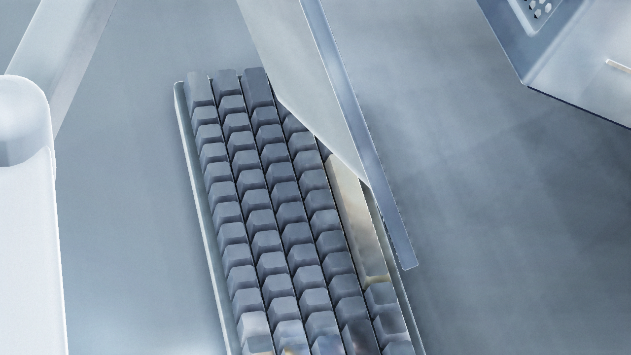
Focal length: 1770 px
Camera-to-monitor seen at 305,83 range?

94.7cm or so.

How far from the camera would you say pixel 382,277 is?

Depth: 101.3cm.

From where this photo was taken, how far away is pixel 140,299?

Pixel 140,299 sits about 103.6cm away.

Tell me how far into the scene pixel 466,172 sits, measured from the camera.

About 112.7cm from the camera.

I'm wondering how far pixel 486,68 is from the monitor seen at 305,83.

Looks like 29.3cm.

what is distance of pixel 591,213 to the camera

The camera is 109.7cm from pixel 591,213.

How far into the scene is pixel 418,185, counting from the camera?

Its depth is about 111.7cm.

